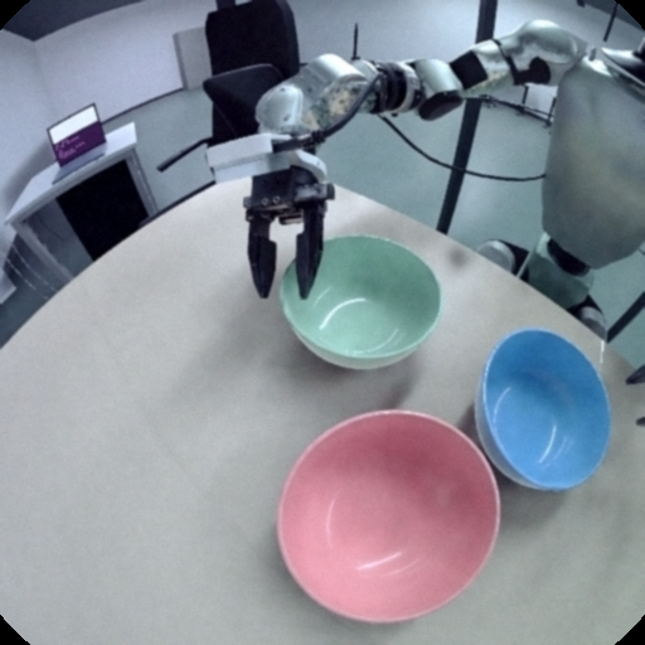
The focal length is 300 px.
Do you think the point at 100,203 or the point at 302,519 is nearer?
the point at 302,519

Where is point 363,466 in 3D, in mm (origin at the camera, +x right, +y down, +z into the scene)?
(30, 105, 200)

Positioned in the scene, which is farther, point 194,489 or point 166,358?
point 166,358

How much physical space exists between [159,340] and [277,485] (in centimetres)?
18.8

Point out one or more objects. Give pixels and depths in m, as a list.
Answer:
- green bowl (388, 299): 0.290 m
- pink bowl (384, 558): 0.161 m
- laptop (82, 146): 0.910 m
- blue bowl (537, 413): 0.217 m

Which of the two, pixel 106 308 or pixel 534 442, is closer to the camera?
pixel 534 442

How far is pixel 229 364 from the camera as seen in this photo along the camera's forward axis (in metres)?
0.263

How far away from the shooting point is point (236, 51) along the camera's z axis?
741 millimetres

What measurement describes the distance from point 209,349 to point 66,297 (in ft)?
0.917

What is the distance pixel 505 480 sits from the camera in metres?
0.191

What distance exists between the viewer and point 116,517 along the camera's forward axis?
175 mm

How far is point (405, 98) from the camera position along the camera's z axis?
249 mm

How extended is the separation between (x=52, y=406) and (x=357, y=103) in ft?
1.339

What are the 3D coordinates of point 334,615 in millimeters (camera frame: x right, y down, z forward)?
(8, 208, 140)

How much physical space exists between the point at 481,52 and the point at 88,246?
67.17 inches

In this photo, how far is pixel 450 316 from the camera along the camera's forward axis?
0.288 m

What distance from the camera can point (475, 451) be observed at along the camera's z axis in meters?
0.157

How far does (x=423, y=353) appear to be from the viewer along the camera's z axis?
265mm
